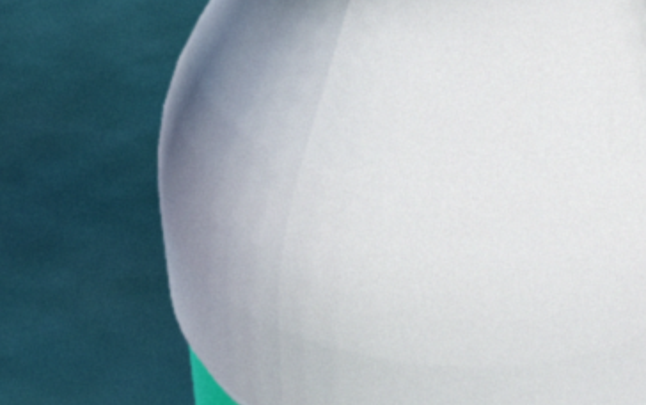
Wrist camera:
Along the viewing direction, how far away is the surface at x=458, y=400? Answer: 0.076 m.
Give the depth of the surface at x=16, y=190 relative to the camera. Answer: 0.247 m.
Depth to the surface at x=403, y=384, please. Answer: 0.076 m.
What's the depth to the surface at x=554, y=244? Answer: 0.072 m.
So how far is the surface at x=458, y=400 from the surface at x=16, y=190? Answer: 0.183 m.
Tell me the distance from the viewpoint to the surface at x=201, y=219. Answer: 0.079 m.
Where along the depth axis is the surface at x=279, y=80, counting from the camera? Answer: 0.075 m.
